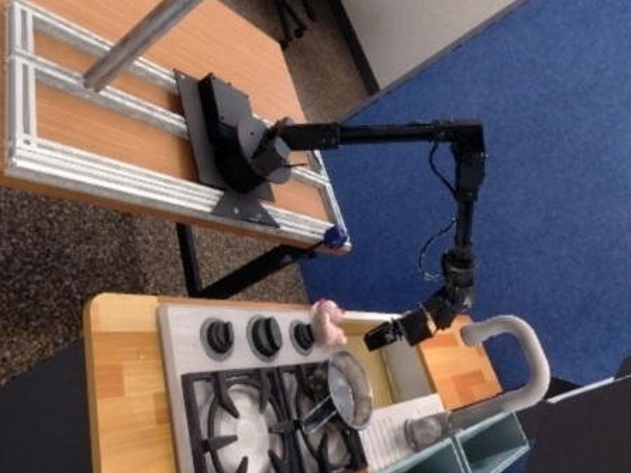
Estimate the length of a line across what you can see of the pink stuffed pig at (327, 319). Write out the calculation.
Physical size: about 6.0 cm
Opposite edges: (327, 301), (329, 344)
Apparent size = sqrt((329 - 327)^2 + (344 - 301)^2) = 43 px
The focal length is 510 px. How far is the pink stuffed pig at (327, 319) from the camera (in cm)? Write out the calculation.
Distance = focal length * physical size / apparent size = 510 * 6.0 / 43 = 71.2 cm
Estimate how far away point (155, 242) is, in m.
1.308
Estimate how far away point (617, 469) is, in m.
0.267
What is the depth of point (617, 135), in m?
1.310
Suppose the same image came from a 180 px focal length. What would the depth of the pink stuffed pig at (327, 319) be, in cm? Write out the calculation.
Distance = focal length * physical size / apparent size = 180 * 6.0 / 43 = 25.1 cm
